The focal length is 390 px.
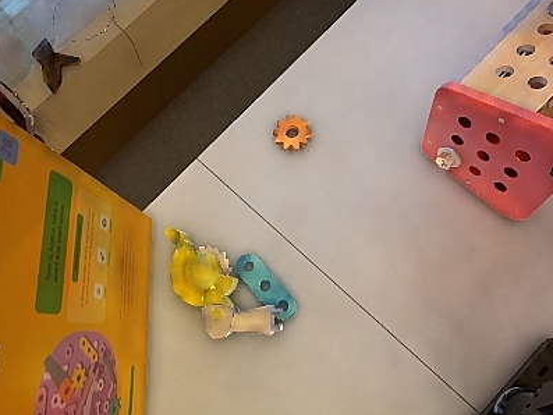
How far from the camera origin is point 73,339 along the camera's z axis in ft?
1.161

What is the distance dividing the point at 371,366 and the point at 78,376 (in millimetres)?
333

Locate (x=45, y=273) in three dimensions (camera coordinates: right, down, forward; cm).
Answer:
(-20.0, 5.9, 32.8)

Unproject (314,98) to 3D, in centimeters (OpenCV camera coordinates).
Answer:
(5.5, -15.7, 60.3)

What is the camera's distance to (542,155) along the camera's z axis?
0.408 meters

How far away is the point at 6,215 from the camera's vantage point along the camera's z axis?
29.4 centimetres

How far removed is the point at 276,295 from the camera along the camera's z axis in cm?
50.5

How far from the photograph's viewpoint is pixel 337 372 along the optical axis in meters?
0.477

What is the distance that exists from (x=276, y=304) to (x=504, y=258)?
0.300 m

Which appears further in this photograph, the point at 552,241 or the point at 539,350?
the point at 552,241

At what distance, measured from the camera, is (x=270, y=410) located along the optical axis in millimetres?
468

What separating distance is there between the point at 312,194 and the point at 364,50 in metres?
0.242

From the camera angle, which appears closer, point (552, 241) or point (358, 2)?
point (552, 241)

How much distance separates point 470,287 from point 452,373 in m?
0.110

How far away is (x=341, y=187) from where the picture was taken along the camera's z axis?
0.555 m

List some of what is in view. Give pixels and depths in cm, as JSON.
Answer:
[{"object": "toy workbench", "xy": [511, 105], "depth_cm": 40.7}, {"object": "orange gear", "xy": [284, 124], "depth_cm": 58.1}]

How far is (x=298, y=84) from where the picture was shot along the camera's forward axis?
612mm
